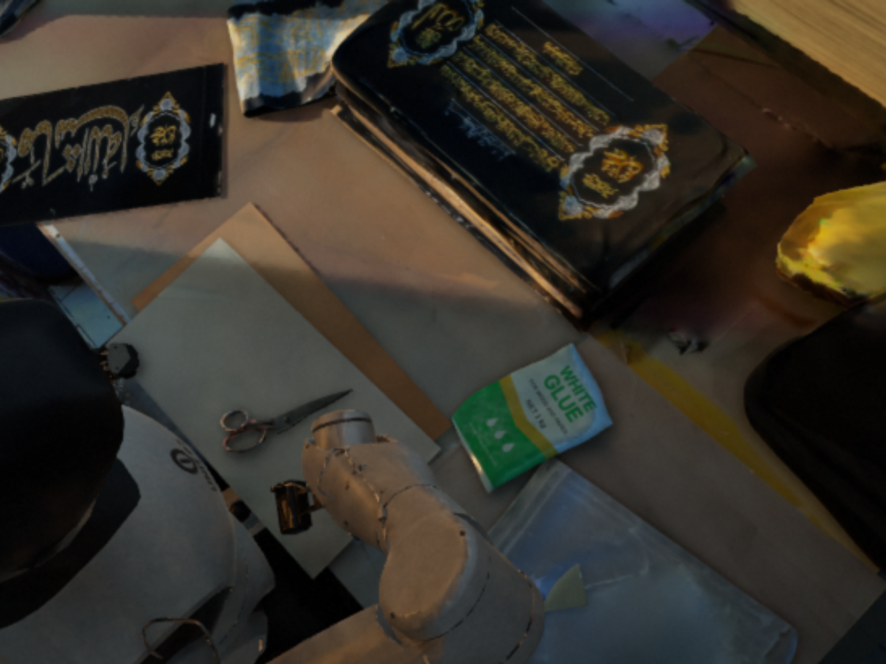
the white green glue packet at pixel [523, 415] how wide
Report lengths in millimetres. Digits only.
138
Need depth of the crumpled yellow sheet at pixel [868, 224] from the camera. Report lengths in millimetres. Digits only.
1106
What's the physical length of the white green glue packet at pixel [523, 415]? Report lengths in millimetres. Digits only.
215
